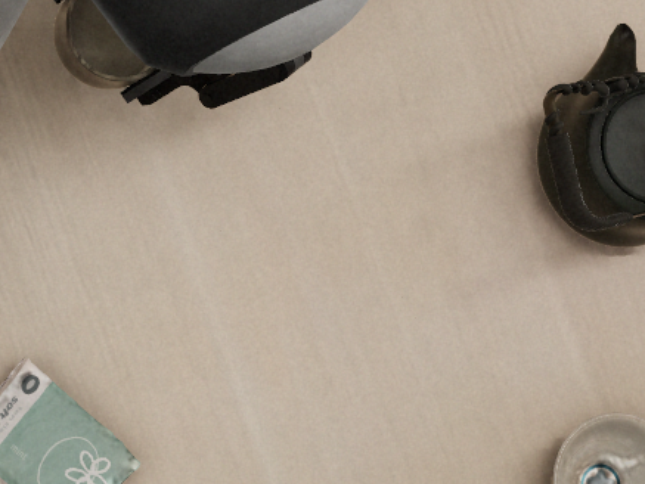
lens-to-black teapot near (x=613, y=211) distance (m): 1.74
the spot at (x=537, y=18) range from camera (m): 1.81
the spot at (x=263, y=71) depth (from camera) (m): 1.62
measured depth of the spot at (x=210, y=396) (m): 1.72
